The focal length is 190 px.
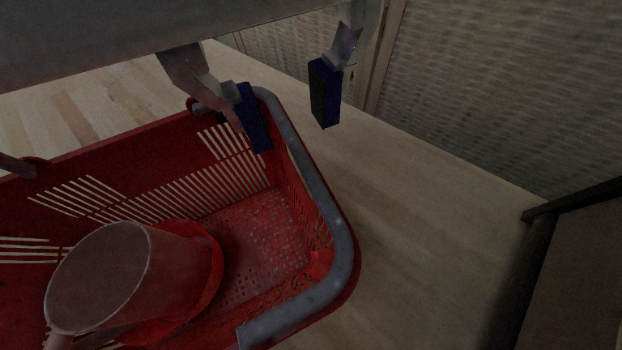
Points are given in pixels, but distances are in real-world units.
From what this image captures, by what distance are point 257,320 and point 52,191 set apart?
237 mm

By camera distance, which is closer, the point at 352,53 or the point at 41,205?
the point at 352,53

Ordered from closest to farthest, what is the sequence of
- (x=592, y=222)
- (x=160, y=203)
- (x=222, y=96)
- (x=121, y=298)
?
(x=222, y=96) → (x=592, y=222) → (x=121, y=298) → (x=160, y=203)

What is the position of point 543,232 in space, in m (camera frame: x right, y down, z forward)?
(0.243, 0.060, 0.200)

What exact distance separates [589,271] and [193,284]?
33.8 cm

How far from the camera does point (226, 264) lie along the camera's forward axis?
0.245m

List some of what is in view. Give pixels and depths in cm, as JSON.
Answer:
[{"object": "basket", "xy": [181, 145], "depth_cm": 19.6}, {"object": "mug", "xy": [87, 296], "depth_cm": 16.7}]

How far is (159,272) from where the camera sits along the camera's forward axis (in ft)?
0.518

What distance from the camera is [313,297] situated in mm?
92

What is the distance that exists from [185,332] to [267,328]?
20.4cm

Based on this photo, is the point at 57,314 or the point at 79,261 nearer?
the point at 57,314

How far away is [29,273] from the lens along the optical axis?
0.548 feet

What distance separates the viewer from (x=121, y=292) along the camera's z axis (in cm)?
19.5

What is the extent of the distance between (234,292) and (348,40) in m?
0.270

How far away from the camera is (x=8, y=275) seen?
157 mm

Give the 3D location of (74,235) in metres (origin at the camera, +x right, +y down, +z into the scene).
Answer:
(-0.255, 0.065, 0.205)

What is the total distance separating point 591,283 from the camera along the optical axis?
137mm

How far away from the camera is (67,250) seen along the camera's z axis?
19.6cm
